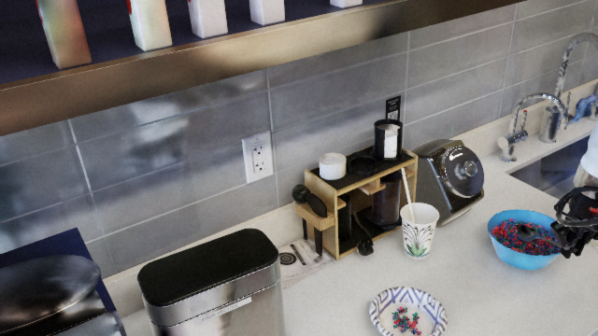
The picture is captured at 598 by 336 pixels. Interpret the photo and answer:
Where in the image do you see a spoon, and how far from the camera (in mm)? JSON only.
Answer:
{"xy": [527, 232], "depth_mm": 1215}

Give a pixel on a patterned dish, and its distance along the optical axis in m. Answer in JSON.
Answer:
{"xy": [391, 300], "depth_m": 1.076}

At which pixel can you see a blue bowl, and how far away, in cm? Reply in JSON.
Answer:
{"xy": [532, 262], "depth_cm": 112.7}

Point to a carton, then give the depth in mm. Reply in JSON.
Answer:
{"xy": [65, 34], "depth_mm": 547}

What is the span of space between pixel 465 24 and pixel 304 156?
56.0 cm

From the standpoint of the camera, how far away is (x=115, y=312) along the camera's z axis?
671 millimetres

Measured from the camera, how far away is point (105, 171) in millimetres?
962

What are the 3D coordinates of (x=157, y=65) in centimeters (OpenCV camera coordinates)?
(-15.9, -11.5, 57.8)

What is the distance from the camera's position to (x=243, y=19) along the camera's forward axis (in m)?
0.713

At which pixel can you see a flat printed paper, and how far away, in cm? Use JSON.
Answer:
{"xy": [294, 279], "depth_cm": 116.9}

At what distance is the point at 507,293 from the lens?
1.100 meters

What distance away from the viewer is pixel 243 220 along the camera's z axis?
1198 millimetres

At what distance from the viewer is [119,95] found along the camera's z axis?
0.568m

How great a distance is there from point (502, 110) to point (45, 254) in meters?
1.335

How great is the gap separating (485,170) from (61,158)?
1.160m

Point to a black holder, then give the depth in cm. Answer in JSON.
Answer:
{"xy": [391, 133], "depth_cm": 119.8}

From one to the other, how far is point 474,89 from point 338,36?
893 mm

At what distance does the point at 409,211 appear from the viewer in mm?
1216

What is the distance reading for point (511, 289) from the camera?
110.9 centimetres

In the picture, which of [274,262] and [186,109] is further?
[186,109]

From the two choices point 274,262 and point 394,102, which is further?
point 394,102

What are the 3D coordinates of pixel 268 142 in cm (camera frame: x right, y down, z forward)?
(-6.7, -5.7, 113.7)

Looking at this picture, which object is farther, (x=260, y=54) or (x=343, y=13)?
(x=343, y=13)
